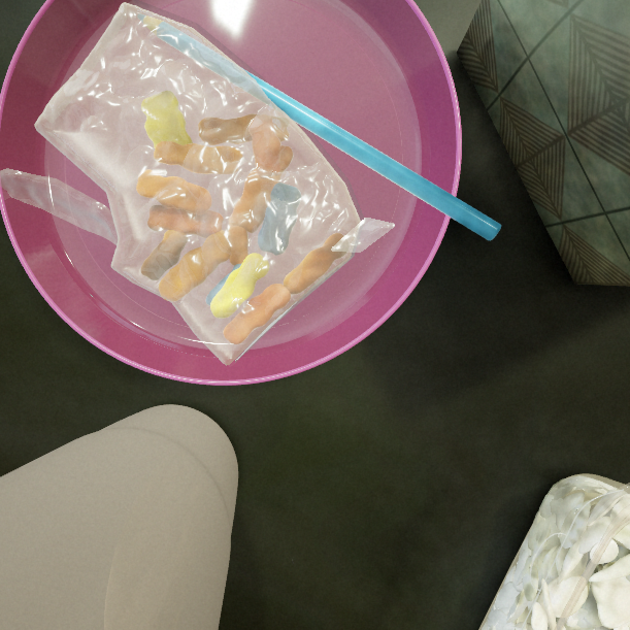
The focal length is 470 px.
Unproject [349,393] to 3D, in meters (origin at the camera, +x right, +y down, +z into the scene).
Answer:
(0.014, 0.034, 0.211)

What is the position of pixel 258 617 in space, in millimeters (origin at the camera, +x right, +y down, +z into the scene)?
(-26, 134, 219)

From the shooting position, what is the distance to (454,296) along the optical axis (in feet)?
0.682

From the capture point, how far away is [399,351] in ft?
0.688

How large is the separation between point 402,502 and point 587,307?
0.378ft

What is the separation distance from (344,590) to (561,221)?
18.1 cm

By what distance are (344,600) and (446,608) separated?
0.044 meters

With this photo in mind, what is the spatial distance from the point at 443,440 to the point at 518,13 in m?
0.164

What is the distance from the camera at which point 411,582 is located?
0.218 m

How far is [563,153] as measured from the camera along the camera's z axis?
0.543 ft

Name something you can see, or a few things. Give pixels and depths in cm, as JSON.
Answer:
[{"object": "pencil", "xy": [467, 219], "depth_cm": 17.5}]

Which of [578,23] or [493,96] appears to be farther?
[493,96]

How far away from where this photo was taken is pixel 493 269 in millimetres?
207

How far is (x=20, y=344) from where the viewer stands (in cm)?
20.9

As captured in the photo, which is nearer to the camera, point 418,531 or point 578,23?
point 578,23

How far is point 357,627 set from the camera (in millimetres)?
219

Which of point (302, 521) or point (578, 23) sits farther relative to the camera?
point (302, 521)

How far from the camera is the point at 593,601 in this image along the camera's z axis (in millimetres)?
192
